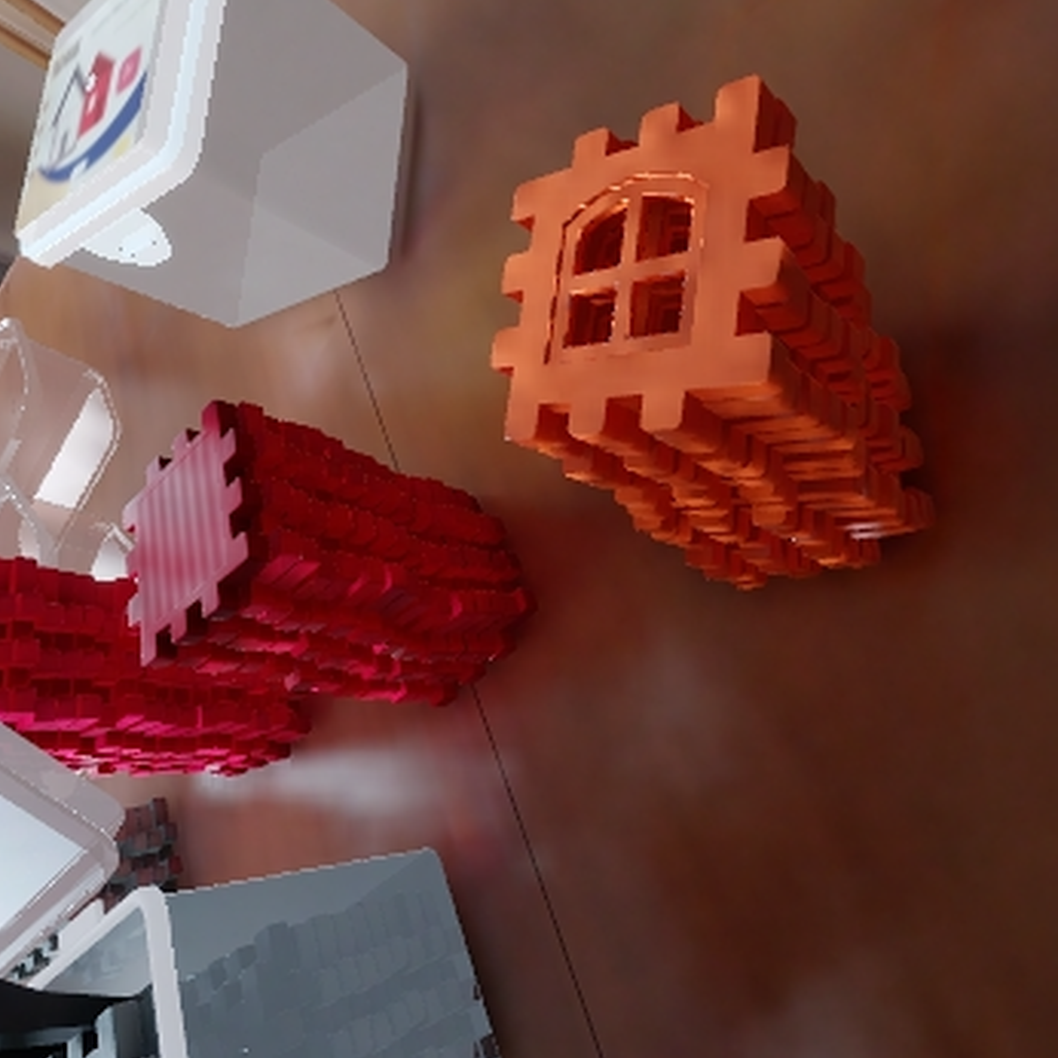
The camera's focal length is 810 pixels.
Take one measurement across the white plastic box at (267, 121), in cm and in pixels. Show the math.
Physical size ~ 13.6 cm
Edge pixels: (48, 75), (400, 149)
Apparent size = sqrt((400 - 48)**2 + (149 - 75)**2) = 360 px
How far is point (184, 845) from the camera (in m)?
0.33
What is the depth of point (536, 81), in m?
0.29
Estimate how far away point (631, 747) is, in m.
0.21
